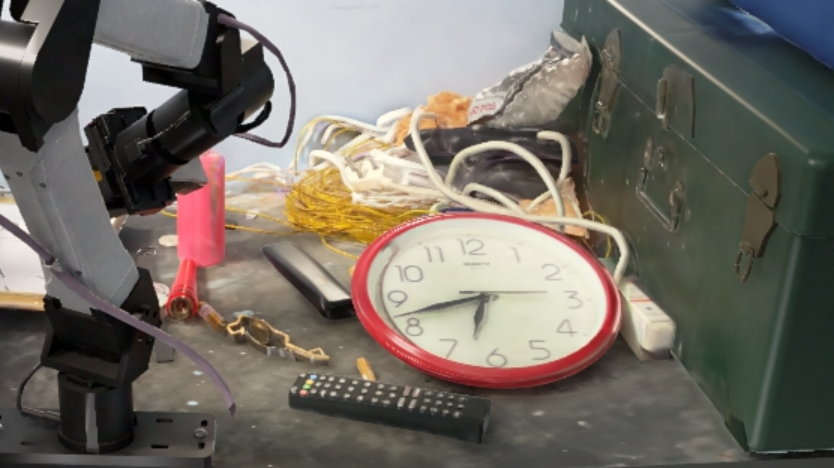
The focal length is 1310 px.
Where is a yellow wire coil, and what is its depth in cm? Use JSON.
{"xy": [315, 195], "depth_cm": 157.6}
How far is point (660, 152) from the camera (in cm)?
129.0
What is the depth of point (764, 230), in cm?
108.8
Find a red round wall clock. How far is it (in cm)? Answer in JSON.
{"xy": [474, 297], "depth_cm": 131.3}
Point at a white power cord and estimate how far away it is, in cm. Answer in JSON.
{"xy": [369, 177], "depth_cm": 152.0}
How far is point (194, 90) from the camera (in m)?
1.117
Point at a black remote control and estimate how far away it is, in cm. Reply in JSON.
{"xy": [443, 408], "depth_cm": 116.9}
